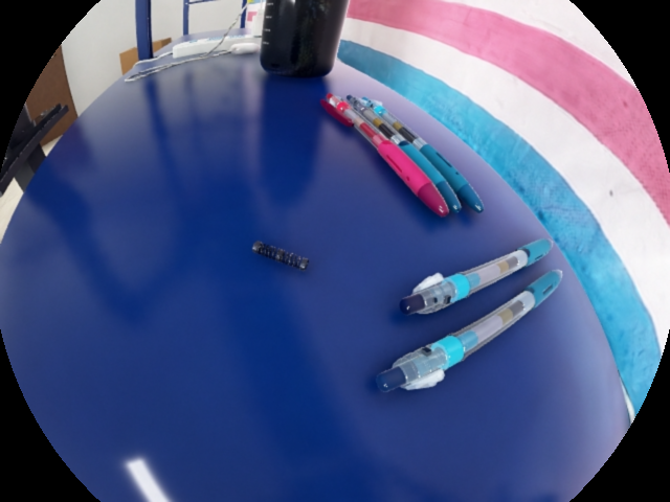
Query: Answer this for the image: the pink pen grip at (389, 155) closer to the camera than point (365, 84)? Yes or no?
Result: Yes
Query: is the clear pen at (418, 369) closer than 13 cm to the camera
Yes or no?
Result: Yes
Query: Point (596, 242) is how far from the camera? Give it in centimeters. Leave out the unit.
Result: 10.6
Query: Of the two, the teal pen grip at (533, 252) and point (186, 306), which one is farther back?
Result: teal pen grip at (533, 252)
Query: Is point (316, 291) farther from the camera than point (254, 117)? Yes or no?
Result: No
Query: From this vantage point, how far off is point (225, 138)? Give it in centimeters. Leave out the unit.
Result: 11.8
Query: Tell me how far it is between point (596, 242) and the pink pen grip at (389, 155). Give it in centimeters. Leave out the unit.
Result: 18.6
